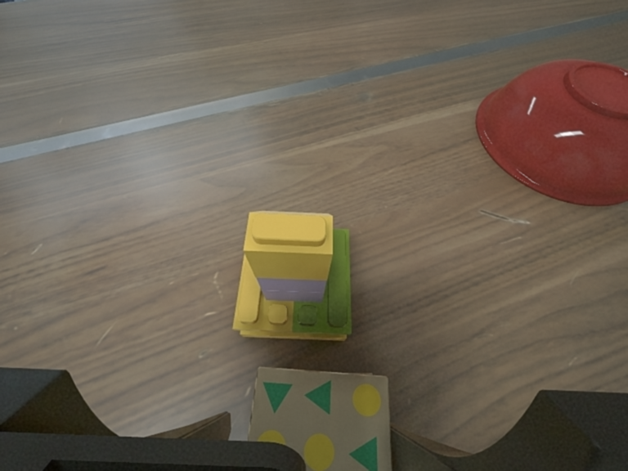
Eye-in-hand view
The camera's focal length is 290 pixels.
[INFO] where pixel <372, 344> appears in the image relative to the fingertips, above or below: above
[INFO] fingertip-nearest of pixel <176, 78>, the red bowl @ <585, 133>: red bowl @ <585, 133>
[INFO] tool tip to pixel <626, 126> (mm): 300
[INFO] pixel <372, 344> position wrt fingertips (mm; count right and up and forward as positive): [42, 9, 46]
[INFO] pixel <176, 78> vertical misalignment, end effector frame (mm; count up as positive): 193
